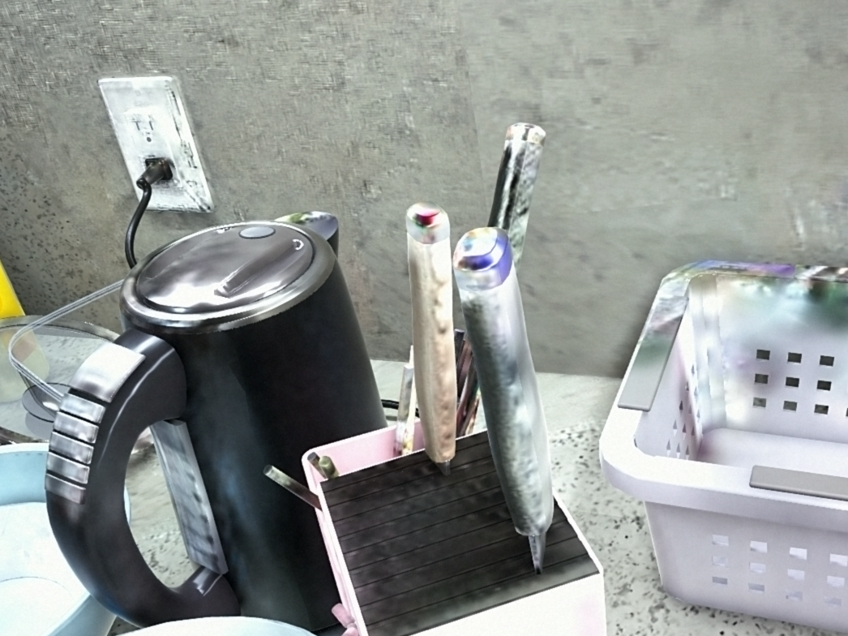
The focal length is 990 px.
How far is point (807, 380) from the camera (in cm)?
70.7
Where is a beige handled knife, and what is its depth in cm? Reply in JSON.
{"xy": [427, 267], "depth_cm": 33.6}
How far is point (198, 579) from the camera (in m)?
0.612
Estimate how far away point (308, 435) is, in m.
0.559
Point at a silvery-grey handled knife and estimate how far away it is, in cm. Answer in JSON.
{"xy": [526, 461], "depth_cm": 31.7}
